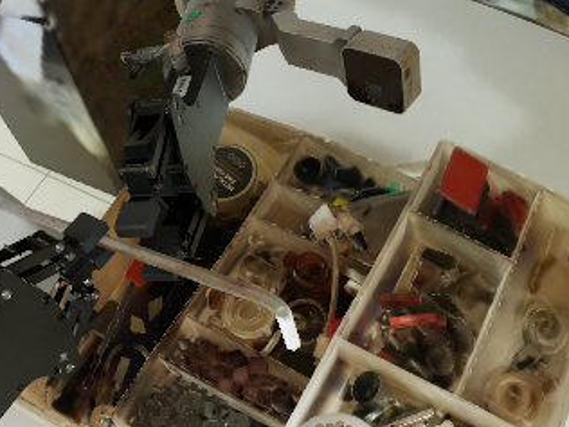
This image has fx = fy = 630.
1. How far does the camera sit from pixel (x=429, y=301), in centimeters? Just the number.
42
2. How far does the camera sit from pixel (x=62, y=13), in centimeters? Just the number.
90
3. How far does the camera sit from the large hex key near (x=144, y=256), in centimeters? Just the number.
30
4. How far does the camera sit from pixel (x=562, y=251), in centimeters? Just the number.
43
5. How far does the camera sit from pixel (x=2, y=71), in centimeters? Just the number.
108
